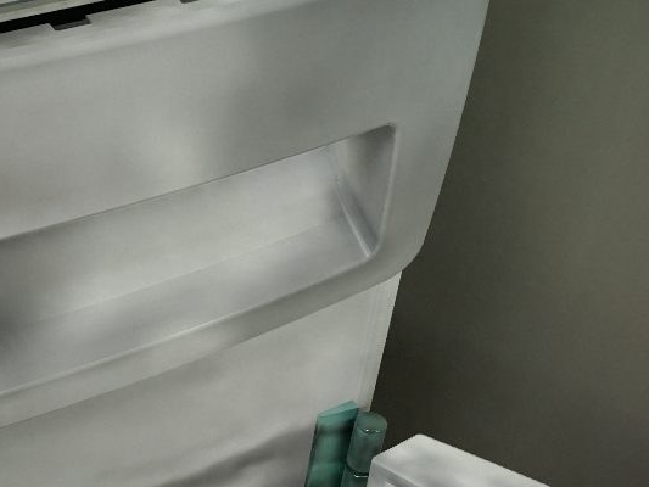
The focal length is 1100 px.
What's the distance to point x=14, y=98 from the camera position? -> 18 centimetres from the camera.
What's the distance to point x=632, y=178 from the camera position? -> 45 centimetres from the camera.
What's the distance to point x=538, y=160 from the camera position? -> 49 centimetres from the camera.
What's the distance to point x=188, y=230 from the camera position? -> 25 centimetres from the camera.
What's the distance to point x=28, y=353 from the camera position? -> 23 centimetres from the camera.
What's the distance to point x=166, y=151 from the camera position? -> 20 centimetres from the camera.
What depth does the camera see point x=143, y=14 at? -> 21 centimetres, roughly.
